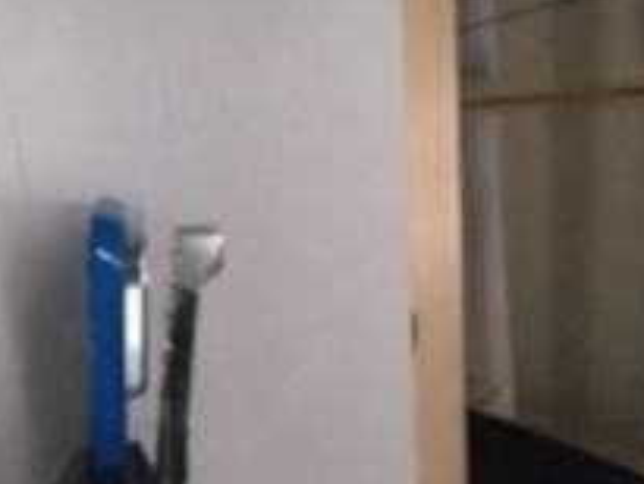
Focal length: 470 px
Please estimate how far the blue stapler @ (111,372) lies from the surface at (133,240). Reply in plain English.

Roughly 3.7 cm in a straight line.

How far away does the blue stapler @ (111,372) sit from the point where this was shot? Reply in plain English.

The camera is 12.4 cm from the blue stapler @ (111,372).

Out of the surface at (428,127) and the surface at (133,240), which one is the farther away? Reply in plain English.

The surface at (428,127) is farther.

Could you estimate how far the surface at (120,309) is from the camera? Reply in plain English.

12.1 cm from the camera.

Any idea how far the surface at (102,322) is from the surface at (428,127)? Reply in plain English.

Approximately 31.7 cm.

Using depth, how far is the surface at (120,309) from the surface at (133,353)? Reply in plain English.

They're about 1.4 cm apart.

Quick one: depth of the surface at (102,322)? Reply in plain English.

About 11.8 cm.

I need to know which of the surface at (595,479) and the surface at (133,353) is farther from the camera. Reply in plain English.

My answer is the surface at (595,479).

